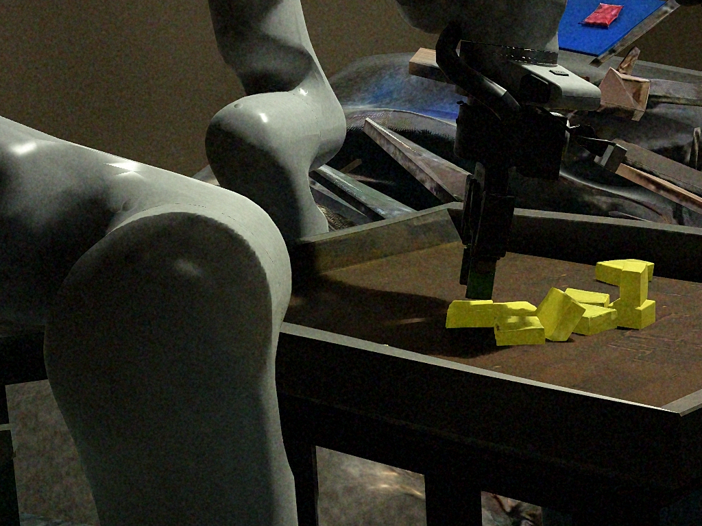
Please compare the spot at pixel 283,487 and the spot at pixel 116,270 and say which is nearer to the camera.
The spot at pixel 116,270.

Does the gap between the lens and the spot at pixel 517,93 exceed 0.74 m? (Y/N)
Y

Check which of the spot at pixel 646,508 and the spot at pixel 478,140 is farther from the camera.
The spot at pixel 478,140 is further away.

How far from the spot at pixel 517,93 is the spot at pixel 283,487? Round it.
approx 0.56 m

